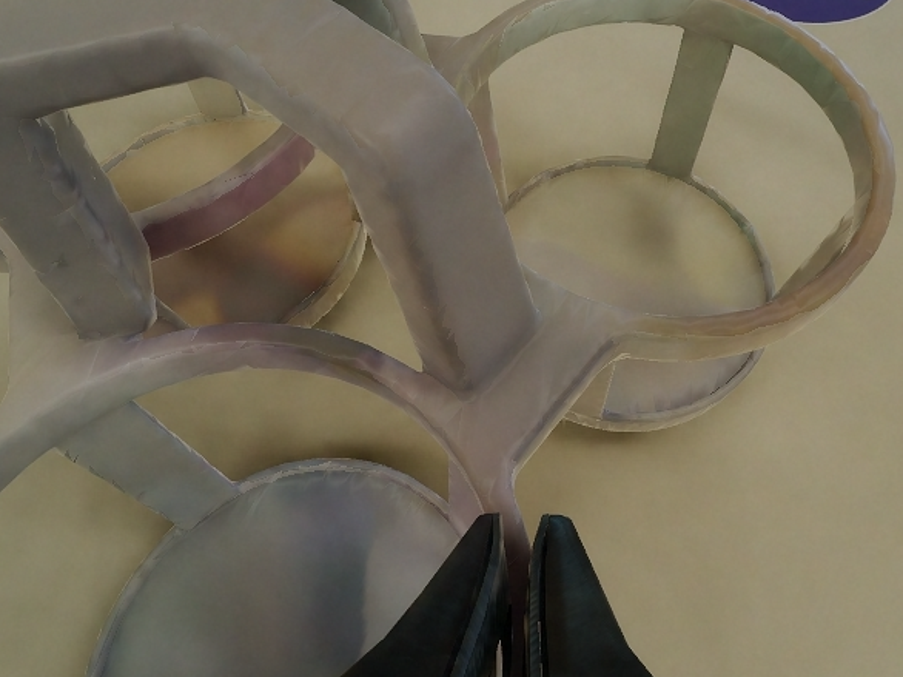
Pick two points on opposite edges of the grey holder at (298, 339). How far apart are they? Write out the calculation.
Physical span ≈ 13.1 cm
Opposite edges: (7, 339), (783, 339)
Span in the image = 783 - 7 = 776 px
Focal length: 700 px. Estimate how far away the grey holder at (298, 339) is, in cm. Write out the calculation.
Depth = focal length * physical span / span in the image = 700 * 13.1 / 776 = 11.8 cm
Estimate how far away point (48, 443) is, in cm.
11.4
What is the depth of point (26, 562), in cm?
16.4
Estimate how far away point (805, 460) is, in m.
0.196
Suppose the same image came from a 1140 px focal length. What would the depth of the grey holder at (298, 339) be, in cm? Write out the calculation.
Depth = focal length * physical span / span in the image = 1140 * 13.1 / 776 = 19.2 cm
